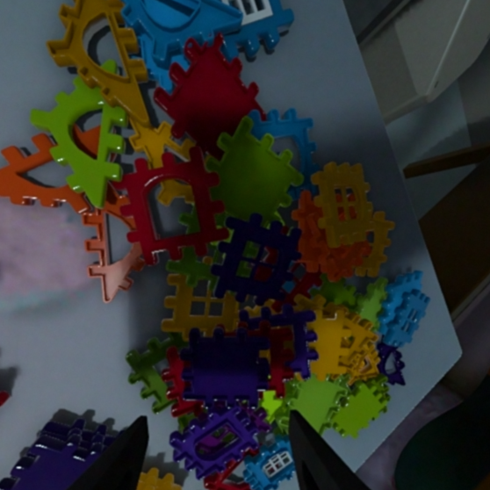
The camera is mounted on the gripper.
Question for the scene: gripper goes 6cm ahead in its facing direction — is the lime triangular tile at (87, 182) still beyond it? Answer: No
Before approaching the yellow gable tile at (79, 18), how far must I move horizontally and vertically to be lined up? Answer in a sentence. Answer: The lateral and vertical move bringing the gripper in line with the yellow gable tile at (79, 18) is 6.3cm to the left and 17.8cm up.
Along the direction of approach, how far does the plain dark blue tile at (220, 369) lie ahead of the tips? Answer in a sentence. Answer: Counting only the direction the gripper points, the plain dark blue tile at (220, 369) is ahead of the jaw tips by 3.6cm.
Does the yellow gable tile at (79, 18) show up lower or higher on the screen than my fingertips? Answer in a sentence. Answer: In the camera image, the yellow gable tile at (79, 18) appears higher than the fingertips.
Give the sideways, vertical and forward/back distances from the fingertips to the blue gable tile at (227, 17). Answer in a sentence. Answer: The three-part move needed to put the fingertips on the blue gable tile at (227, 17) is 0.4cm to the right, 18.7cm up and 4.9cm forward.
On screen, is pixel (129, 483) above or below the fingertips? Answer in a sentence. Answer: Pixel (129, 483) appears below the fingertips in the 2D image.
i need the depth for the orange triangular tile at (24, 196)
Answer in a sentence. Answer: The distance between the lens and the orange triangular tile at (24, 196) is 9.1cm.
